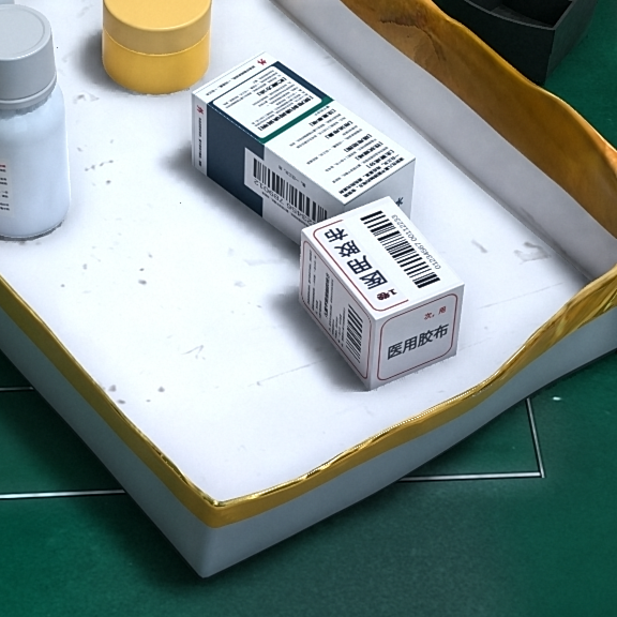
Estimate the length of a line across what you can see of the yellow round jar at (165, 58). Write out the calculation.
True size: about 4.0 cm
Opposite edges: (103, 58), (209, 59)
Size in pixels = sqrt((209 - 103)^2 + (59 - 58)^2) = 106 px
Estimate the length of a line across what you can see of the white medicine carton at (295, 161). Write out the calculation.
True size: about 4.8 cm
Opposite edges: (259, 215), (337, 102)
Size in pixels = sqrt((337 - 259)^2 + (215 - 102)^2) = 137 px
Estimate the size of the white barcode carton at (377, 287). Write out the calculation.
True size: about 6.0 cm
Opposite edges: (324, 220), (437, 363)
Size in pixels = sqrt((437 - 324)^2 + (363 - 220)^2) = 182 px
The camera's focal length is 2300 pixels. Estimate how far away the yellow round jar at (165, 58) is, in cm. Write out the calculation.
Distance from the camera = focal length * true size / size in pixels = 2300 * 4.0 / 106 = 86.8 cm
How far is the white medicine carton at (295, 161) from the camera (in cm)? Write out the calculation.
Distance from the camera = focal length * true size / size in pixels = 2300 * 4.8 / 137 = 80.6 cm
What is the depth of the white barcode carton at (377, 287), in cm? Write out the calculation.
Distance from the camera = focal length * true size / size in pixels = 2300 * 6.0 / 182 = 75.8 cm
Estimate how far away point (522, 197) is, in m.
0.804
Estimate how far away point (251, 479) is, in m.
0.726
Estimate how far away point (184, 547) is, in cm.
70.0
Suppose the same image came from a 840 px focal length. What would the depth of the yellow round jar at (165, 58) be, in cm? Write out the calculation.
Distance from the camera = focal length * true size / size in pixels = 840 * 4.0 / 106 = 31.7 cm
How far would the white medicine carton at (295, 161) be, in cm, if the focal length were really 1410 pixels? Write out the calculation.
Distance from the camera = focal length * true size / size in pixels = 1410 * 4.8 / 137 = 49.4 cm
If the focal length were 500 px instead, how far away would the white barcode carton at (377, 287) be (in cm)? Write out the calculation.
Distance from the camera = focal length * true size / size in pixels = 500 * 6.0 / 182 = 16.5 cm
